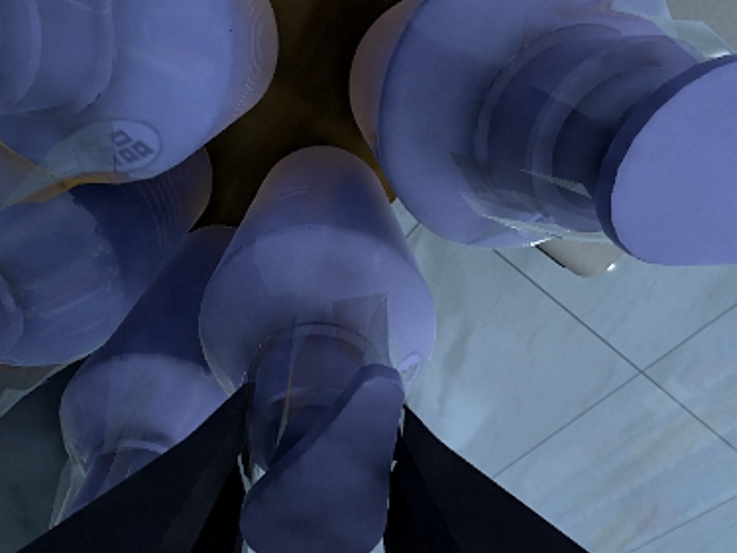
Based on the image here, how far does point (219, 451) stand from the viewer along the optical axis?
72 millimetres

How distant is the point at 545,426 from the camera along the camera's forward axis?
1297 millimetres

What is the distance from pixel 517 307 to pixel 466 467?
108.3 cm

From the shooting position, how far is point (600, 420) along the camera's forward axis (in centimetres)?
130.7

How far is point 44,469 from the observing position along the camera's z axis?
0.531ft

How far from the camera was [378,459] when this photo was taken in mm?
73

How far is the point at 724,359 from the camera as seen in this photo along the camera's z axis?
1239mm

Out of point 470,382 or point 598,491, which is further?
point 598,491

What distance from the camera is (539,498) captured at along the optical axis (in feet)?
4.79

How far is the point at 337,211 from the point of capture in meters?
0.14

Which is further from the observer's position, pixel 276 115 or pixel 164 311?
pixel 276 115

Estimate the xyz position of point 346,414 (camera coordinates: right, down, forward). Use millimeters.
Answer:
(-4, 23, 69)

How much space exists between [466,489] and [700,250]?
5.3cm

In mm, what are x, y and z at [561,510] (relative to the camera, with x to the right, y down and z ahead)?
(681, 842, 1504)

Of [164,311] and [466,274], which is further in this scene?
[466,274]

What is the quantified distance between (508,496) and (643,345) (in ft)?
4.40

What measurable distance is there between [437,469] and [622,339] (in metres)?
1.29
